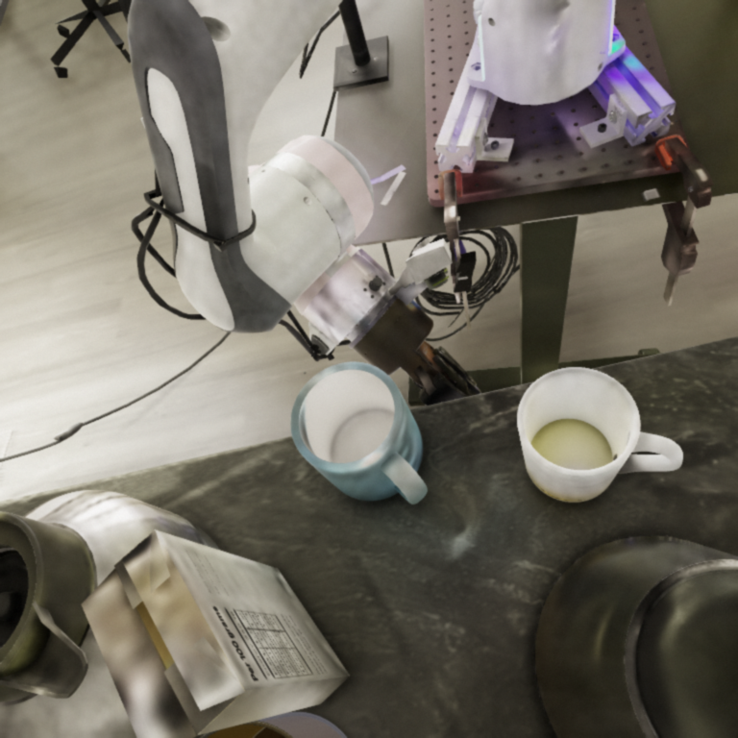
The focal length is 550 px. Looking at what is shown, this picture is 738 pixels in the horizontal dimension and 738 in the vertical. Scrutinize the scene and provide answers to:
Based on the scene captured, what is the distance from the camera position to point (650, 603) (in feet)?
0.748

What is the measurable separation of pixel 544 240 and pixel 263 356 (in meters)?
1.007

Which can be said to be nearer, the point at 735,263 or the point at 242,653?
the point at 242,653

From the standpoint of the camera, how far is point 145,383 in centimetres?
168.0

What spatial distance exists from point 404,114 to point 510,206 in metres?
0.239

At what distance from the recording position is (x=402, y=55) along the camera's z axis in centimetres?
86.3

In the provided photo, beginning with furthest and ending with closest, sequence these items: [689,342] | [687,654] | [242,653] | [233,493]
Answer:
1. [689,342]
2. [233,493]
3. [242,653]
4. [687,654]

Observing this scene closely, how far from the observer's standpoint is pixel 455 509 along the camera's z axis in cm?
42.1

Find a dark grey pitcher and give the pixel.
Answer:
(593, 685)

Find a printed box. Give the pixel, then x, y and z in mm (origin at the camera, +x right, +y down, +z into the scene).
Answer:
(168, 614), at (-96, 118, 267)

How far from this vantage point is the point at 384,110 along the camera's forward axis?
32.15 inches

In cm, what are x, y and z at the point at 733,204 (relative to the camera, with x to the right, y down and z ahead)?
(94.4, -42.7, 143.5)

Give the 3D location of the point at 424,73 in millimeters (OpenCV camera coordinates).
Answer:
(83, -443, 831)

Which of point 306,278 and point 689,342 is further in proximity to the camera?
point 689,342

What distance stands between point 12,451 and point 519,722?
1.799m

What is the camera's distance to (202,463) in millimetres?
497

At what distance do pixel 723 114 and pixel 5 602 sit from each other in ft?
2.789

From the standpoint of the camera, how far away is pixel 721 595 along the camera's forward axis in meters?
0.223

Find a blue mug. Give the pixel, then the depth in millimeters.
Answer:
[338, 412], 455 millimeters

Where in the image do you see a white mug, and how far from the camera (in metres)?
(578, 404), 0.396 metres

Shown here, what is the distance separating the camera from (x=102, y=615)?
276 millimetres
